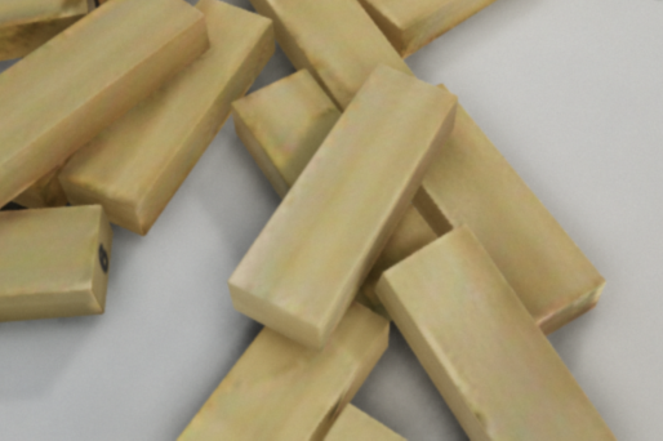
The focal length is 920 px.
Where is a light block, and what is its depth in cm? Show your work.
Location: (66, 89)
Edges: (45, 42), (108, 126)
Apparent size = sqrt((108 - 45)^2 + (126 - 42)^2) = 105 px
Real size ≈ 1.9 cm
Distance = focal length * real size / apparent size = 920 * 1.9 / 105 = 16.6 cm
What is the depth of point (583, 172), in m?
0.179
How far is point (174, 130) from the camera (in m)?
0.170
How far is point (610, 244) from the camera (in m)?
0.170
